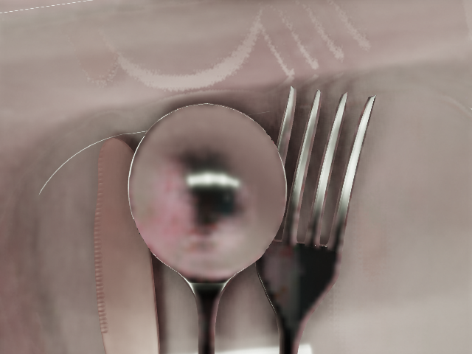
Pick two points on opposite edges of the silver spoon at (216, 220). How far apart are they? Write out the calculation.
Actual size: about 3.6 cm
Endpoints: (151, 252), (286, 186)
Size in pixels = sqrt((286 - 151)^2 + (252 - 186)^2) = 150 px
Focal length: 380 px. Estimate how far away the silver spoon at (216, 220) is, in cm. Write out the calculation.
Depth = focal length * actual size / size in pixels = 380 * 3.6 / 150 = 9.1 cm
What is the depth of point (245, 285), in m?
0.103
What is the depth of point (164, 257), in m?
0.092
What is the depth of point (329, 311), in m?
0.107
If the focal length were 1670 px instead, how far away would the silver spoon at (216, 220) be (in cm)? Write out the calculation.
Depth = focal length * actual size / size in pixels = 1670 * 3.6 / 150 = 40.1 cm
